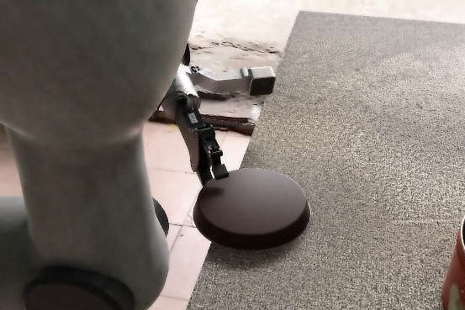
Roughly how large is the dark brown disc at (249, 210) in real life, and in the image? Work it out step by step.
Physical size ≈ 15.2 cm
Edge pixels: (193, 210), (310, 210)
Apparent size = 310 − 193 = 117 px
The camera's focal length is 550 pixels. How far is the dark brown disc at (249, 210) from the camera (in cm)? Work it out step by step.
Depth = focal length × physical size / apparent size = 550 × 15.2 / 117 = 71.5 cm
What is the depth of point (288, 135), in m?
0.890
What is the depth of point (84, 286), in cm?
50.0
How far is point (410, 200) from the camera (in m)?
0.765
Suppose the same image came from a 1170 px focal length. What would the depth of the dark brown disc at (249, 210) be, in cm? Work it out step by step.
Depth = focal length × physical size / apparent size = 1170 × 15.2 / 117 = 152.0 cm
